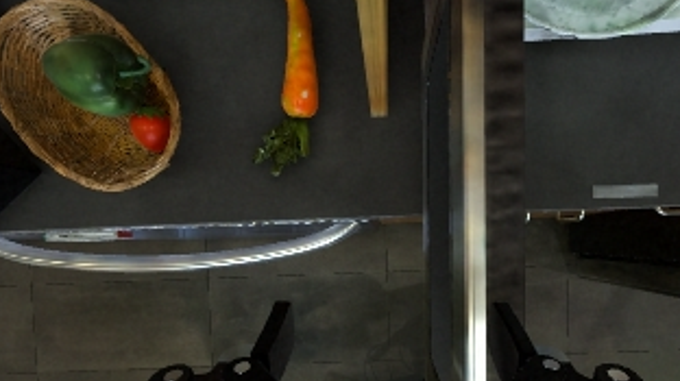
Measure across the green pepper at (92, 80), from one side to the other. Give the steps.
Actual span: about 8.0 cm
Edges: (80, 106), (114, 37)
Apparent span = sqrt((114 - 80)^2 + (106 - 37)^2) = 77 px
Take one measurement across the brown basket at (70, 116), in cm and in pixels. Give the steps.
Actual span: about 22.9 cm
Edges: (6, 12), (158, 173)
Apparent span = sqrt((158 - 6)^2 + (173 - 12)^2) = 221 px
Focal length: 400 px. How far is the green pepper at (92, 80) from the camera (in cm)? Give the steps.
Distance = focal length * actual span / apparent span = 400 * 8.0 / 77 = 41.6 cm
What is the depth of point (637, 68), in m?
0.476
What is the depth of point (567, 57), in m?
0.477
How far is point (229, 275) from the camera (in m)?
1.349
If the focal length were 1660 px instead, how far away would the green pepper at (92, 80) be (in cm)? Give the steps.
Distance = focal length * actual span / apparent span = 1660 * 8.0 / 77 = 172.5 cm
